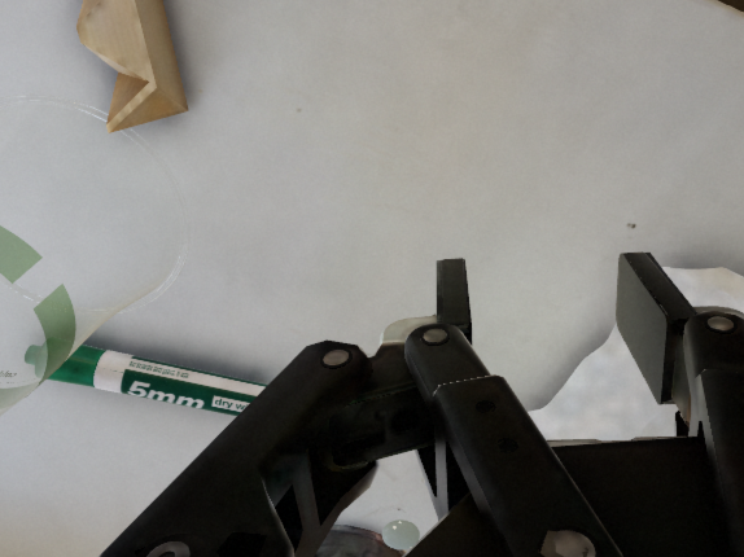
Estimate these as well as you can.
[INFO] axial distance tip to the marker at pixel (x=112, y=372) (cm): 8.1
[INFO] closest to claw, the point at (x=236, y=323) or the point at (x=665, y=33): point at (x=665, y=33)
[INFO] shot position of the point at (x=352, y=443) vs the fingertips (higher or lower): lower
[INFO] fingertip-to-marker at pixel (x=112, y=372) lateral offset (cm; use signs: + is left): 16.4
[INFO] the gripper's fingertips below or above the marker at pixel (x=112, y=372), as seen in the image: above
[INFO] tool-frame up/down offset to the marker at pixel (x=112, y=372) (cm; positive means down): 8.0
